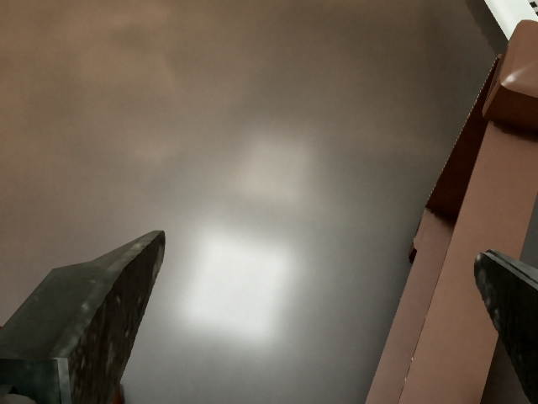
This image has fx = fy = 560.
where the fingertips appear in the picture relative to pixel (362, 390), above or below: Above.
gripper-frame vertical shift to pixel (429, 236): Down 9.2 cm.
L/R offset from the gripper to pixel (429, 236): Right 8.7 cm.
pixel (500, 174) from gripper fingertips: 11.0 cm.
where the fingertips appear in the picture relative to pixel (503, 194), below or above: Below.
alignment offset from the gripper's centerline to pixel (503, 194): Right 7.3 cm, down 1.2 cm.
